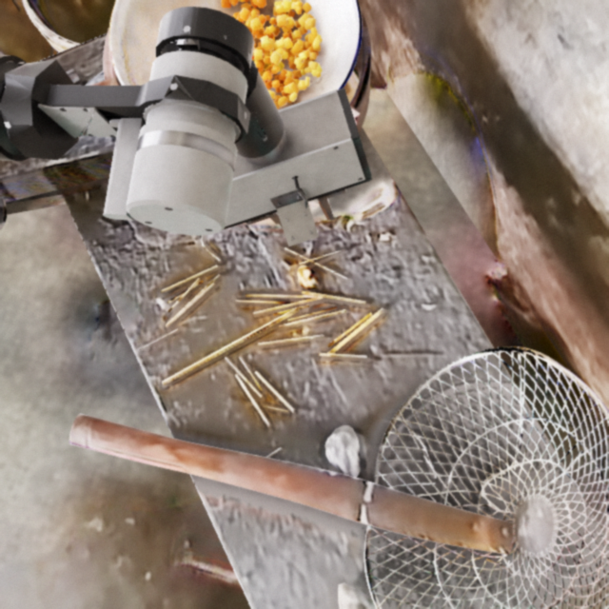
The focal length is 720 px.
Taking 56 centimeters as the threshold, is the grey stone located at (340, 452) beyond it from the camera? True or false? True
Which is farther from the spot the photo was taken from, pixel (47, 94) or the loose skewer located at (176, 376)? The loose skewer located at (176, 376)
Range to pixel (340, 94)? 53.9 centimeters
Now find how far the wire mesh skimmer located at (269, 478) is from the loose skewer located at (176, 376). 16.6 centimeters
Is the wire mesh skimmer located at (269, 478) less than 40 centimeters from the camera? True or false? False
